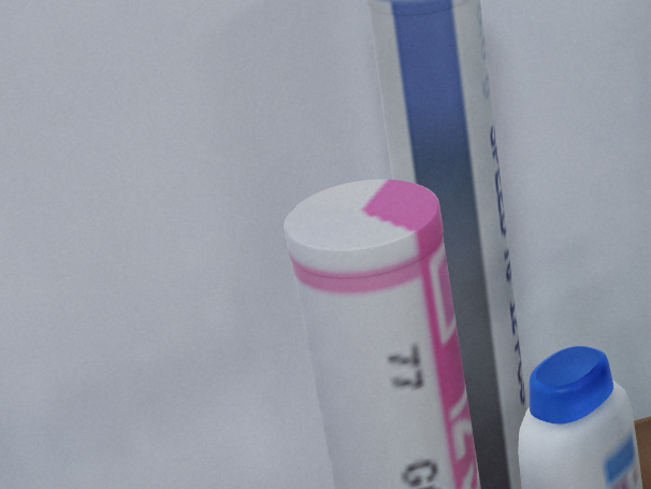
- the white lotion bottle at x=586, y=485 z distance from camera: 114.8 cm.
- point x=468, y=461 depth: 98.7 cm.
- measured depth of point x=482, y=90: 121.5 cm.
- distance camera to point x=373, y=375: 94.2 cm.
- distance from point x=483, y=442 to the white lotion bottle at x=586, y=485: 16.5 cm.
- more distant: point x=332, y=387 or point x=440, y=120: Point x=440, y=120.
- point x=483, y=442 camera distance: 130.7 cm.
